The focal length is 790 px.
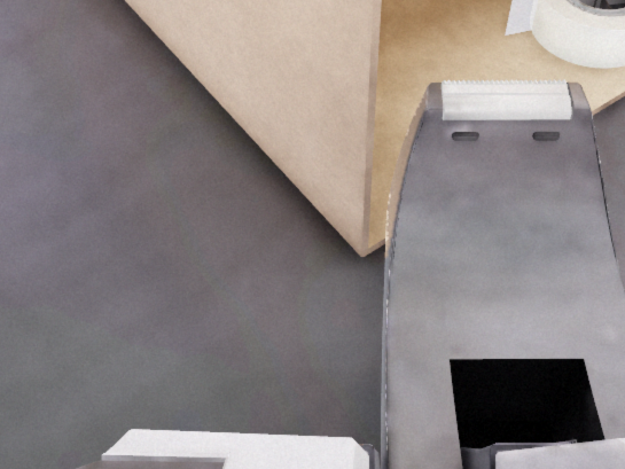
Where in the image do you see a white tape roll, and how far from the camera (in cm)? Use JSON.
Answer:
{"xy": [595, 25], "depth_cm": 28.8}

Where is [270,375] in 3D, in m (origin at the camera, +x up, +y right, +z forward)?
(-0.041, -0.012, 0.233)

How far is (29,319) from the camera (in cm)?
24.7

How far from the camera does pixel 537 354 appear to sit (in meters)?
0.157

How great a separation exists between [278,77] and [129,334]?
8.9 centimetres

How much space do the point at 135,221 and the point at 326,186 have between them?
6.7cm

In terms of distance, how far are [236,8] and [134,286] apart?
9.2 cm

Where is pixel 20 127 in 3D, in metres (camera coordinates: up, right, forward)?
(0.039, -0.108, 0.296)

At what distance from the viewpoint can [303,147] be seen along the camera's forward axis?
0.817ft

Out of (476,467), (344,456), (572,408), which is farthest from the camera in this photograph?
(572,408)

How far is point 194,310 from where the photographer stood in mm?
247

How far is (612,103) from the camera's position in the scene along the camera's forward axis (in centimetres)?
29.5

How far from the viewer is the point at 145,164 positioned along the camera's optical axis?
283mm

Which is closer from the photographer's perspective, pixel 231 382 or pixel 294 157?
pixel 231 382

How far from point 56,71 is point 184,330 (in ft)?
0.435

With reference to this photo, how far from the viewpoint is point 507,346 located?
0.159 metres

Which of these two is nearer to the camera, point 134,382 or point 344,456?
point 344,456

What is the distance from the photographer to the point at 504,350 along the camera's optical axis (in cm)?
15.8
